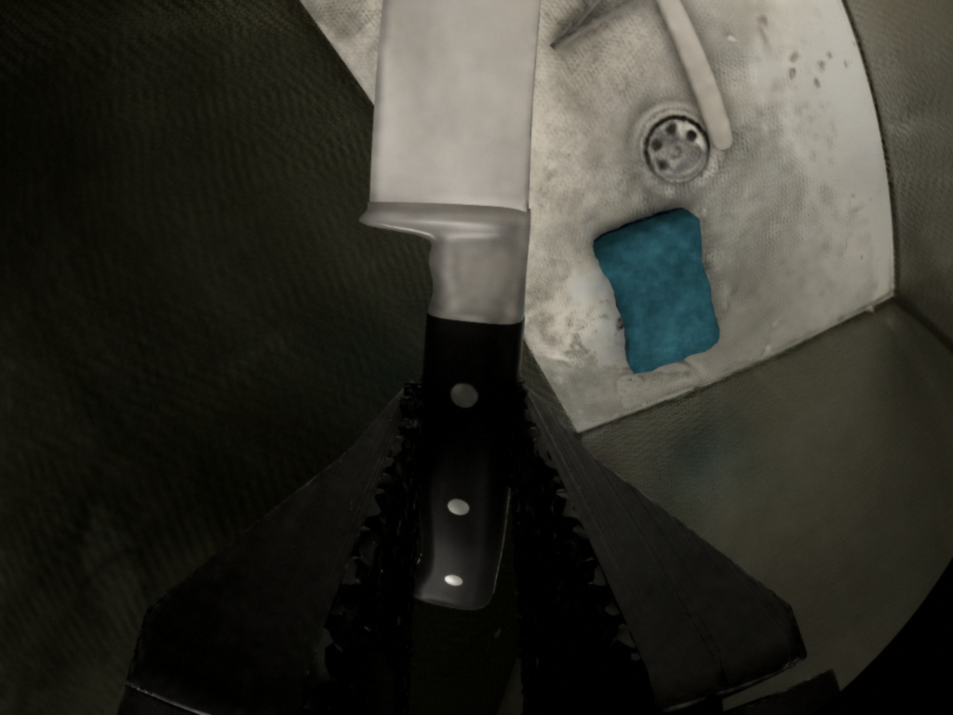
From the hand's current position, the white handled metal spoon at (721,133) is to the right.
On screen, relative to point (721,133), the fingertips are lower.
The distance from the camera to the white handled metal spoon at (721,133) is 0.206 m.
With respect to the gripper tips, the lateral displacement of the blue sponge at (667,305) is 0.134 m right.
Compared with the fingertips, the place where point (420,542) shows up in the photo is lower.
